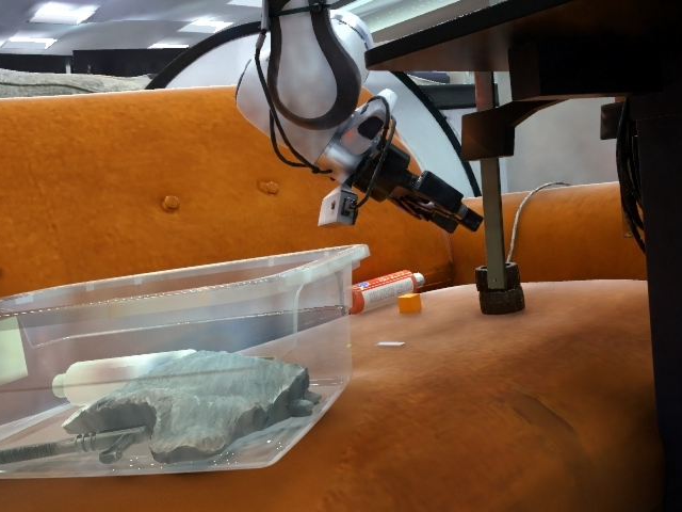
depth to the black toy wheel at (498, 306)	848 millimetres.
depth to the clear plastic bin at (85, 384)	456 millimetres.
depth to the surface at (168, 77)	1237 millimetres.
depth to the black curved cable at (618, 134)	684 millimetres.
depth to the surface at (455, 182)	1716 millimetres.
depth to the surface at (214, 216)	975 millimetres.
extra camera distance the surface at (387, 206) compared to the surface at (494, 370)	532 millimetres.
